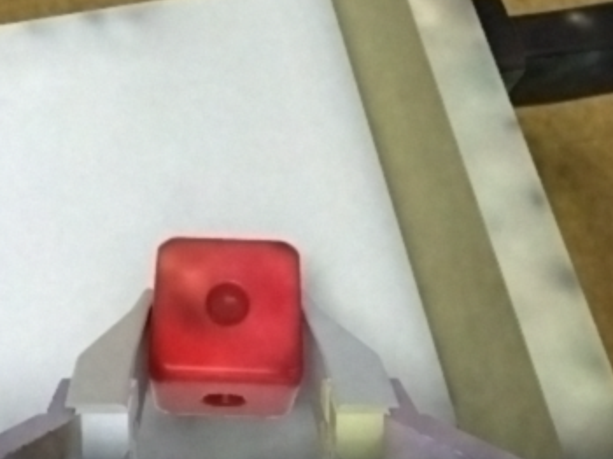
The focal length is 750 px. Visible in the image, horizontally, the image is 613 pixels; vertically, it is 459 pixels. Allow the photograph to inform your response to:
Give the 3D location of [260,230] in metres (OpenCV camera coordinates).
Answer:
(-0.015, 0.000, 0.242)

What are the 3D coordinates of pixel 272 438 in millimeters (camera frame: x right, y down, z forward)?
(-11, 60, 226)

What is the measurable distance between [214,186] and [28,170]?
0.202 feet

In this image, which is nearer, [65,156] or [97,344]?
[97,344]

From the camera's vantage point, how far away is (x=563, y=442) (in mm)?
173

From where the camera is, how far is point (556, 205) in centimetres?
37.3

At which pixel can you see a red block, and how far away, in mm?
(237, 324), 177 mm

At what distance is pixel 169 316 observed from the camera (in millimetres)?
176

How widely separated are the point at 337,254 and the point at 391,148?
0.124 ft

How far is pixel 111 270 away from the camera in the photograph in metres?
0.232

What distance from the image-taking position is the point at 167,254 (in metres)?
0.183

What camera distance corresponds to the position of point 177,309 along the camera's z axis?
6.97 inches

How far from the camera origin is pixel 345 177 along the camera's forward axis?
25.1cm

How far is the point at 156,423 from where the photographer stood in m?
0.222

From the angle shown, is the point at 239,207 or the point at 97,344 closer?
the point at 97,344

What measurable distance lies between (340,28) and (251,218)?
77mm

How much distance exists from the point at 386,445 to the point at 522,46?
124 millimetres
